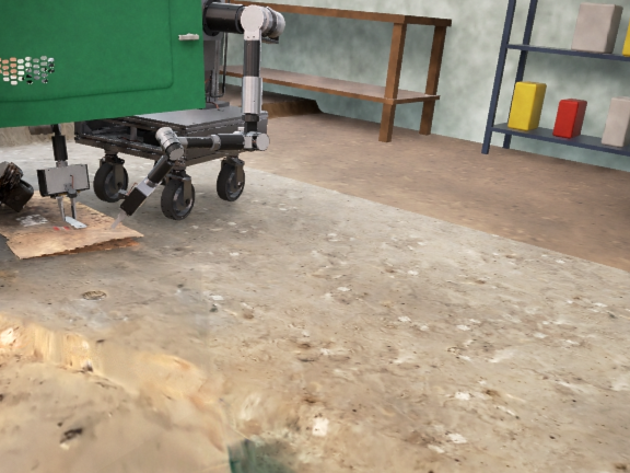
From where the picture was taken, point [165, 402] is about 1.43m away.
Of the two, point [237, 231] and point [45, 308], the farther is point [237, 231].
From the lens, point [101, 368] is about 1.52m away.
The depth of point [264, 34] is 2.23m.
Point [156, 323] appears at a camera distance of 1.68m.
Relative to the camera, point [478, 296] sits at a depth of 2.10m.
